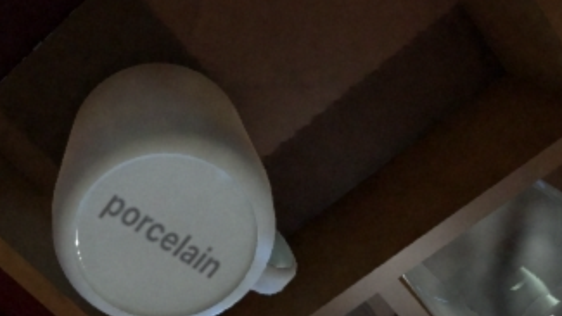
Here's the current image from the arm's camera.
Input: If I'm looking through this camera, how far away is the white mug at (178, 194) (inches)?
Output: I'd estimate 7.3 inches.
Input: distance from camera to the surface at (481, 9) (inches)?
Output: I'd say 10.4 inches.
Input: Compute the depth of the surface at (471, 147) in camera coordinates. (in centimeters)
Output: Looks like 26.7 centimeters.
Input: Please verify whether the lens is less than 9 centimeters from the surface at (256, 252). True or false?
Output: False.
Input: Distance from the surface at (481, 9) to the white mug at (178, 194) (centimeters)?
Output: Just about 14.9 centimeters.
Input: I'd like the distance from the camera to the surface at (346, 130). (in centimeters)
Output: That's 28.7 centimeters.
